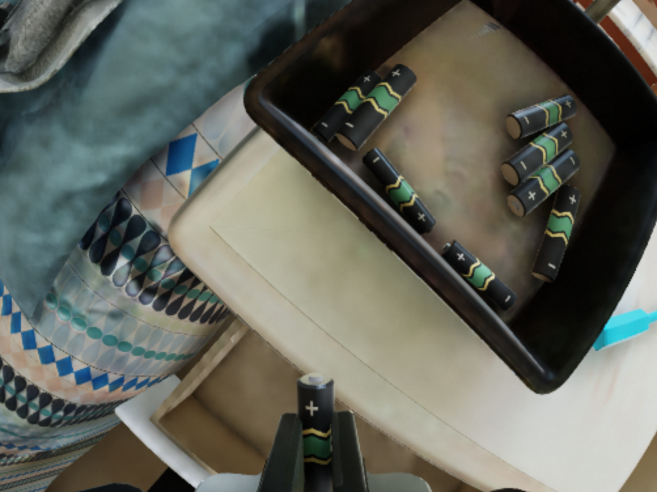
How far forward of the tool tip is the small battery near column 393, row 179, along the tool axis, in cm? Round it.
about 5 cm
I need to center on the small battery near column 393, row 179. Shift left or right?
right
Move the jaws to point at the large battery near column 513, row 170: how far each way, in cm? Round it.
right by 9 cm, up by 9 cm
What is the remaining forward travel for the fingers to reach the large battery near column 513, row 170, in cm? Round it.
about 4 cm
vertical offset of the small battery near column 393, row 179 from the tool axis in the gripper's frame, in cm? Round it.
up by 9 cm
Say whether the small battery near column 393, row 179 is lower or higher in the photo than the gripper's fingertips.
higher
